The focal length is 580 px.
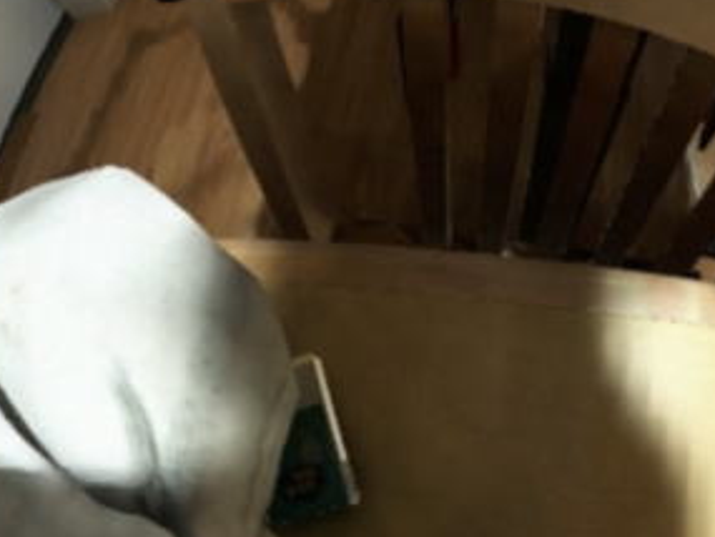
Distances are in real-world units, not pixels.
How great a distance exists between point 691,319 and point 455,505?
5.10 inches

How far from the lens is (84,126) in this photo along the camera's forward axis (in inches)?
55.33

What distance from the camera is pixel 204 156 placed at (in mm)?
1270

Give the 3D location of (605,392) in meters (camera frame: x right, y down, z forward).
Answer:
(0.101, 0.049, 0.215)

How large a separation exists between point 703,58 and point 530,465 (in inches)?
7.80

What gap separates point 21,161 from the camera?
4.686 ft

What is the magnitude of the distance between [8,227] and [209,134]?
1.17 m

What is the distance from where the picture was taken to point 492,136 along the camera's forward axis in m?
0.33

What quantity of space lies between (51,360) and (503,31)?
0.765 ft

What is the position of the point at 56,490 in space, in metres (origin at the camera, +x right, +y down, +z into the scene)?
(-0.073, 0.047, 0.116)

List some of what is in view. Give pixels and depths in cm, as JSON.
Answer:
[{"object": "white cloth", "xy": [41, 332], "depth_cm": 14.9}]

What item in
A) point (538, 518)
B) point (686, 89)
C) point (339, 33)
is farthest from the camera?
point (339, 33)

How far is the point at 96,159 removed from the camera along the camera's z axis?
1.35 metres

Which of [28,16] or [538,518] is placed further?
[28,16]

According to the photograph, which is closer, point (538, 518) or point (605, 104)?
point (538, 518)

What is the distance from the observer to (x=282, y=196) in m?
0.41

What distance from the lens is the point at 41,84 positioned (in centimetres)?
152.4

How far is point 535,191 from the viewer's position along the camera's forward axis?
689 mm
